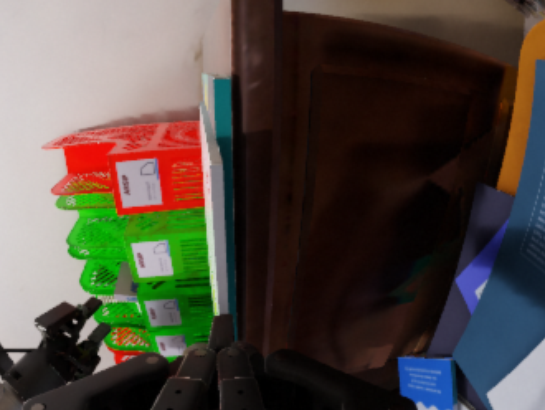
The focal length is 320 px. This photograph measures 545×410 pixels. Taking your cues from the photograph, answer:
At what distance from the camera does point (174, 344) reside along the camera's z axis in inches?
19.72

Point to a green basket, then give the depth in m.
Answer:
(165,314), 0.460 m

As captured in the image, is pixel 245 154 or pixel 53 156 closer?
pixel 245 154

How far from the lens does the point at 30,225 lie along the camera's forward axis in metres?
0.584

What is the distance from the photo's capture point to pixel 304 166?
0.207m

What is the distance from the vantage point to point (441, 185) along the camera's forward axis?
23.3cm

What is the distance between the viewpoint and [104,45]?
0.482m

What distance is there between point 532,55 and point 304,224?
0.715 ft

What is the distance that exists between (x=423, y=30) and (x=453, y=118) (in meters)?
0.563

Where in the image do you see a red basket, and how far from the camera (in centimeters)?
[142, 166], 35.8 centimeters

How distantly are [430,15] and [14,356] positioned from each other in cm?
156.5

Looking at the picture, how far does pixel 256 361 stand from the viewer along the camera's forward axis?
11.4cm

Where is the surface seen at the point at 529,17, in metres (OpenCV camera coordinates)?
(0.756, -0.558, 0.604)

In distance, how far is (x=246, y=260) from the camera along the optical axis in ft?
0.618

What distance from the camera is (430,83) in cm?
19.4

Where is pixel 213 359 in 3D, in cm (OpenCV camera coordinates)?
(-2.1, 5.8, 10.8)

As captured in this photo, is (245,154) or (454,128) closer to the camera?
(245,154)

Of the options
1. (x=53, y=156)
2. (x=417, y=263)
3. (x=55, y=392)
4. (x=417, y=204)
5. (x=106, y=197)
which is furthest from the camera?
(x=53, y=156)

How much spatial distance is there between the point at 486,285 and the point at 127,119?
608mm
